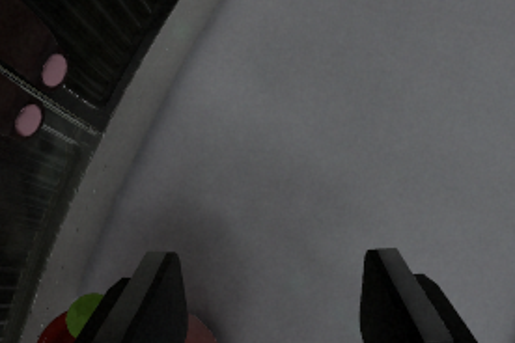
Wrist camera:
gap fingertips the spot at pixel 260,319	0.159 meters
the spot at pixel 299,140 L/R of the fingertips	Right
range to the spot at pixel 299,140	0.255 meters
